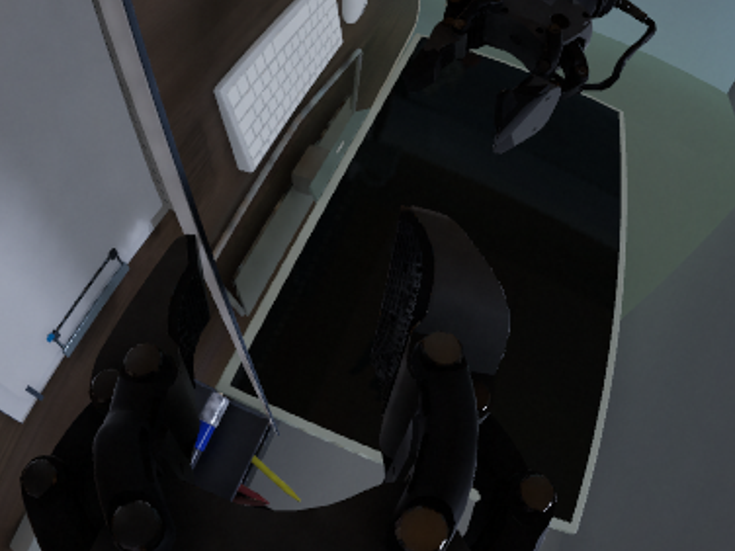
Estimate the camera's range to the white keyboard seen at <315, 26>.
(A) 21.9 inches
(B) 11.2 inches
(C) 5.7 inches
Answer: A
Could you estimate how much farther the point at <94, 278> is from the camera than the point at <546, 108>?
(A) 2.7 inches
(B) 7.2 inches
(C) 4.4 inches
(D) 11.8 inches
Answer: A
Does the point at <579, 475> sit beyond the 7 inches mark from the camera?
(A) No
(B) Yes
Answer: B
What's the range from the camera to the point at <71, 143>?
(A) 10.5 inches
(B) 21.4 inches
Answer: A
